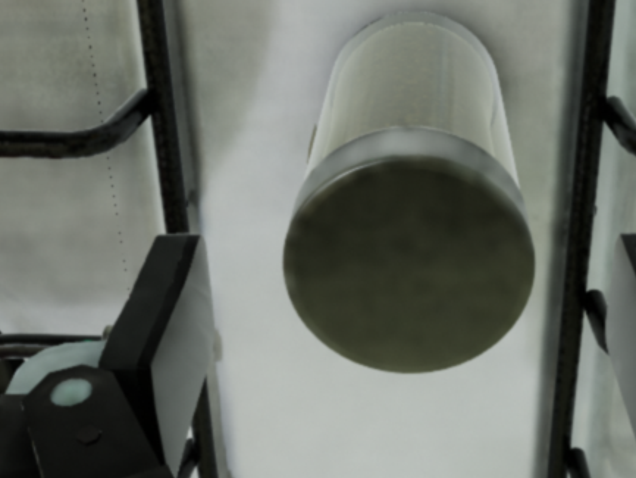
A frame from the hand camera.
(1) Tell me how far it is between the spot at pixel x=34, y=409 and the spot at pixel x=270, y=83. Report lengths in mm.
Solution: 149 millimeters
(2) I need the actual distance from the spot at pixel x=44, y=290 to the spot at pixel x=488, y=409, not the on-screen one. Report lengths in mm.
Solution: 145 millimeters
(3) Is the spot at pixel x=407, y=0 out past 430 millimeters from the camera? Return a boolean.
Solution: False
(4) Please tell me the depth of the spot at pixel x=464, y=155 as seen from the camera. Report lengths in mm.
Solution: 163 millimeters
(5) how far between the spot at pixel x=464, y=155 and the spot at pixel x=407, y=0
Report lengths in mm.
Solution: 88 millimeters
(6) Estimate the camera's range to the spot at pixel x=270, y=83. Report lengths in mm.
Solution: 253 millimeters
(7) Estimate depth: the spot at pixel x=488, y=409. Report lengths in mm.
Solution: 296 millimeters
